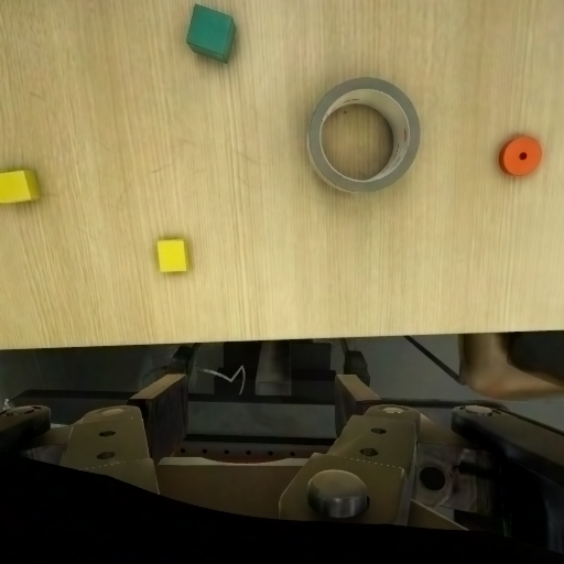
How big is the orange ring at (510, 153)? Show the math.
True size: about 3.8 cm
Edge pixels: (499, 155), (541, 155)
Size in pixels = 541 - 499 = 42 px
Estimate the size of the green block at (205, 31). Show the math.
True size: about 3.9 cm
Edge pixels: (189, 26), (233, 41)
Size in pixels = sqrt((233 - 189)^2 + (41 - 26)^2) = 46 px
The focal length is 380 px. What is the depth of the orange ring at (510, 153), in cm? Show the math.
Depth = focal length * true size / size in pixels = 380 * 3.8 / 42 = 34.4 cm
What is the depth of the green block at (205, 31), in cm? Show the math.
Depth = focal length * true size / size in pixels = 380 * 3.9 / 46 = 32.2 cm
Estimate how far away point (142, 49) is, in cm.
35.6
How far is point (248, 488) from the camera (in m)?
0.056
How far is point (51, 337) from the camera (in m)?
0.426
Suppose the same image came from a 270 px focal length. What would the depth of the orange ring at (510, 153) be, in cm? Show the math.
Depth = focal length * true size / size in pixels = 270 * 3.8 / 42 = 24.4 cm
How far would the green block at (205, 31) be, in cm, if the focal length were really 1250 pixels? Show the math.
Depth = focal length * true size / size in pixels = 1250 * 3.9 / 46 = 106.0 cm
